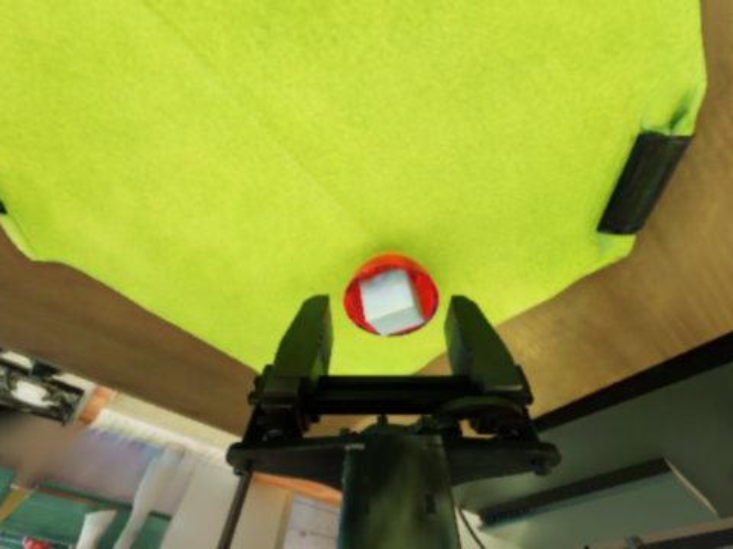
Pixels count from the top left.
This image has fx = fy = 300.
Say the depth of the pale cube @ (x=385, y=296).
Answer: Approx. 14.4cm.
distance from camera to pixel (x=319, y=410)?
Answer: Approx. 10.8cm.
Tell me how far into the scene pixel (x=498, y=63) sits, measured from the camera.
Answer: Approx. 11.5cm.
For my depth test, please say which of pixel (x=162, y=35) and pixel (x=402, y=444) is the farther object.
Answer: Pixel (x=162, y=35).
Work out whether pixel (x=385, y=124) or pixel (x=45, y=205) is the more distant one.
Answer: Pixel (x=45, y=205).
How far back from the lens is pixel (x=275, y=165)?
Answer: Approx. 14.2cm.
